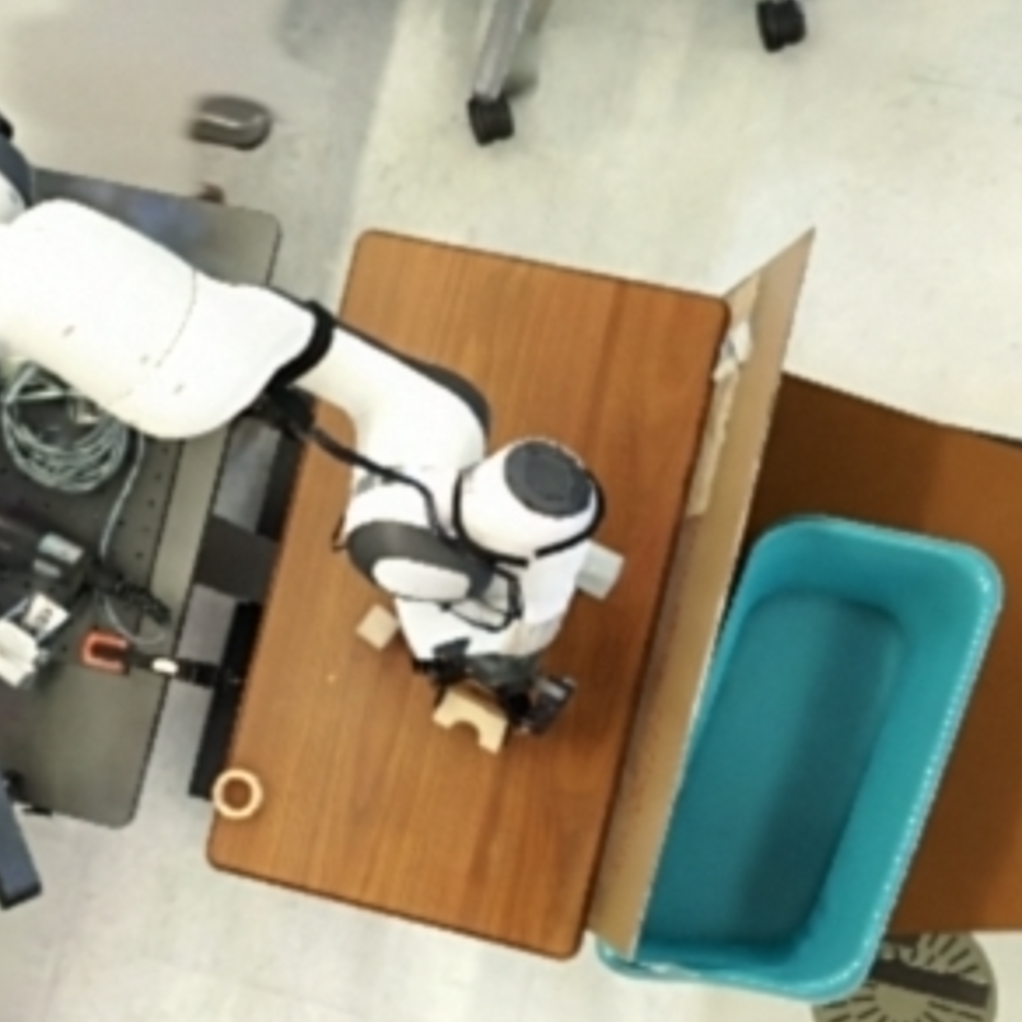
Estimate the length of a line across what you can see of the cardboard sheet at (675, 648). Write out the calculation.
Real span ≈ 60.1 cm
Edges: (605, 940), (770, 259)
Apparent span = sqrt((770 - 605)^2 + (940 - 259)^2) = 701 px
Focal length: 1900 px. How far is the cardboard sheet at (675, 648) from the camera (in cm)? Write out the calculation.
Distance from the camera = focal length * real span / apparent span = 1900 * 60.1 / 701 = 162.9 cm
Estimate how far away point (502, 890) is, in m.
1.664
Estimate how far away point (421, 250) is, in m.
1.727
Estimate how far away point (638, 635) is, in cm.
166.2
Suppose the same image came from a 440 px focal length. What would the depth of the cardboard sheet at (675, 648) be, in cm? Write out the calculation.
Distance from the camera = focal length * real span / apparent span = 440 * 60.1 / 701 = 37.7 cm
